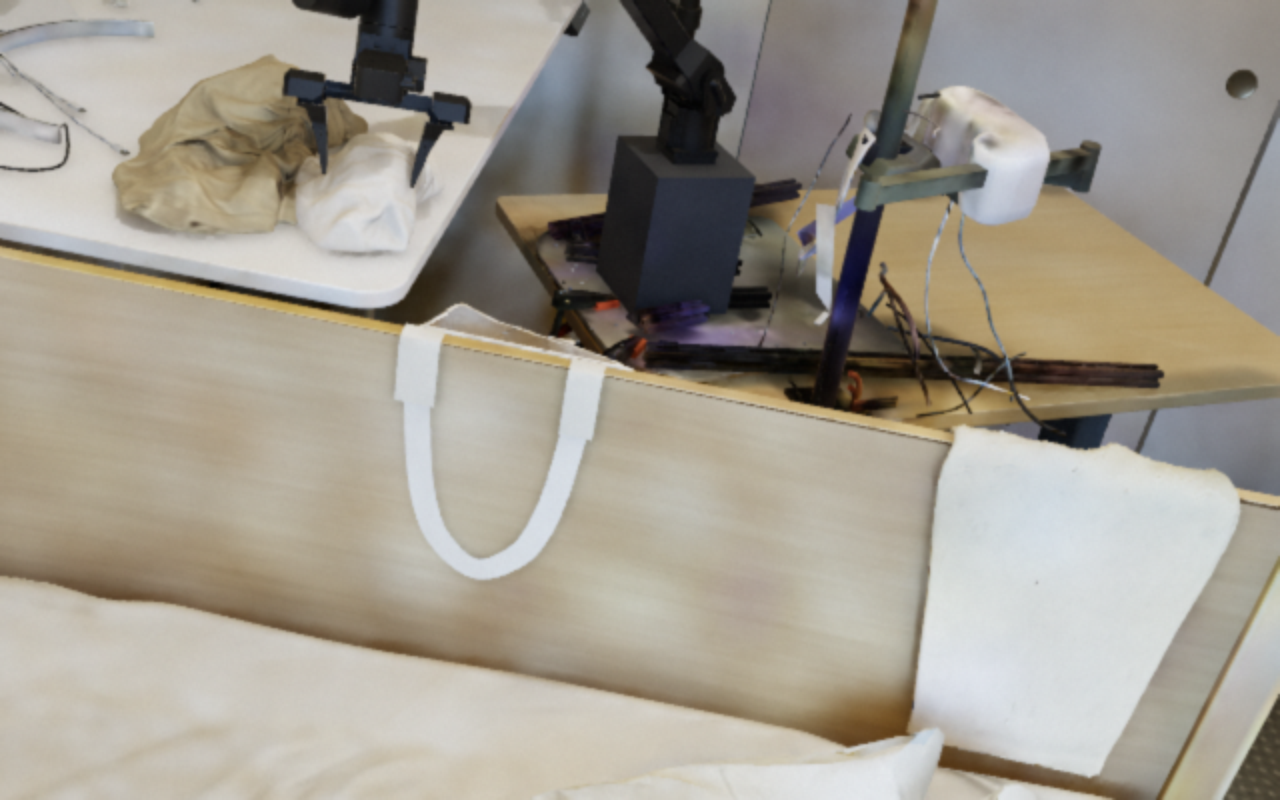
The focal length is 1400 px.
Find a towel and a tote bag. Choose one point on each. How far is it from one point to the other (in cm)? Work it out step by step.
Towel: pixel (1053, 561), depth ≈ 129.2 cm
Tote bag: pixel (589, 385), depth ≈ 127.2 cm
Difference in the image plane ≈ 45.8 cm
Depth difference = 129.2 − 127.2 = 2.0 cm
Distance = √(difference in the image plane² + depth difference²) = √(45.8² + 2.0²) = 45.8 cm
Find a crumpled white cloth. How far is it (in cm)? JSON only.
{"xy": [369, 177], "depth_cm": 144.0}
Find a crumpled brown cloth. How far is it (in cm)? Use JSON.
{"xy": [207, 145], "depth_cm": 150.9}
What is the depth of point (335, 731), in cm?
130.4
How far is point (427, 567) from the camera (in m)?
1.409
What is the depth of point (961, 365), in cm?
184.5
